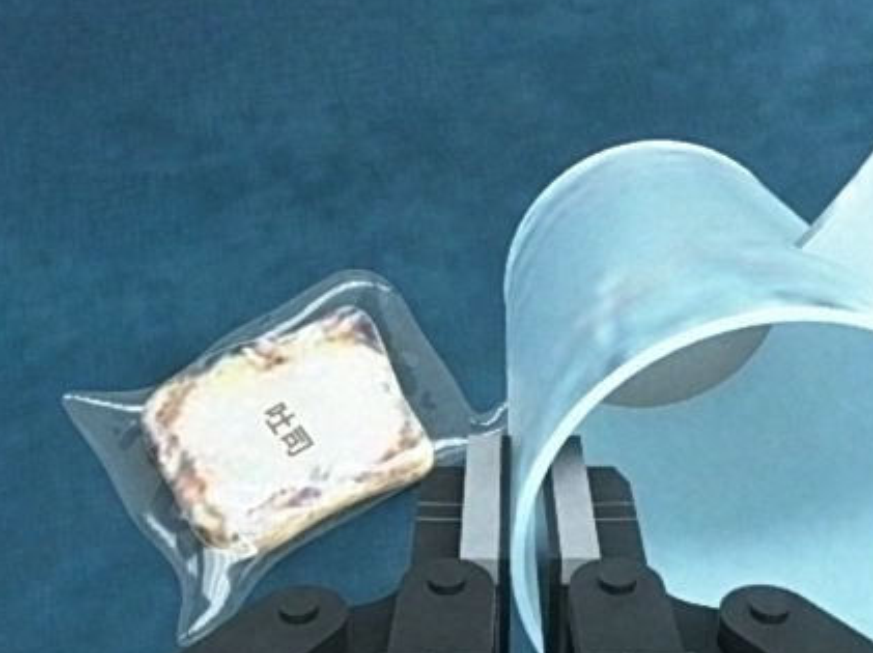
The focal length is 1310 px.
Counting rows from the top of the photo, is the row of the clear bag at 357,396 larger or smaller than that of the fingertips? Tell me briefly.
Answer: The row number is smaller for the clear bag at 357,396.
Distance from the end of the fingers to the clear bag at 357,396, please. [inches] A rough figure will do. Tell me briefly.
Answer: Distance is 11 inches.
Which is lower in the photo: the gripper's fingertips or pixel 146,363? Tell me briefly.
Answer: In the photo, the gripper's fingertips appear lower than pixel 146,363.
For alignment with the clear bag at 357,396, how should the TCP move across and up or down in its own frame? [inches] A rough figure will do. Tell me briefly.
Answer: Go 2 inches left and 4 inches down.
